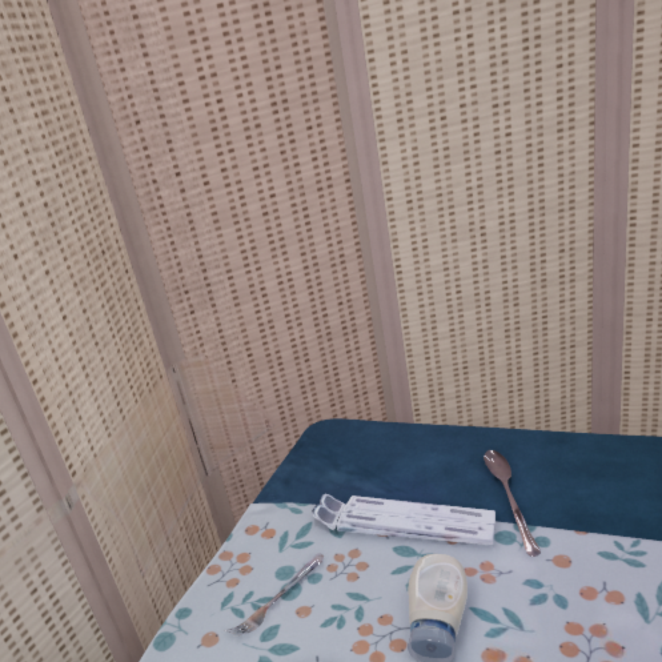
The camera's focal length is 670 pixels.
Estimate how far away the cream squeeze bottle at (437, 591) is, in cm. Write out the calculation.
Real size ≈ 7.0 cm
Edge pixels: (409, 584), (466, 599)
Apparent size = √((466 - 409)² + (599 - 584)²) = 59 px
Depth = focal length × real size / apparent size = 670 × 7.0 / 59 = 79.5 cm
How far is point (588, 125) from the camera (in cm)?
124.4
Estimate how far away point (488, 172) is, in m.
1.28
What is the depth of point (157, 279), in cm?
122.7
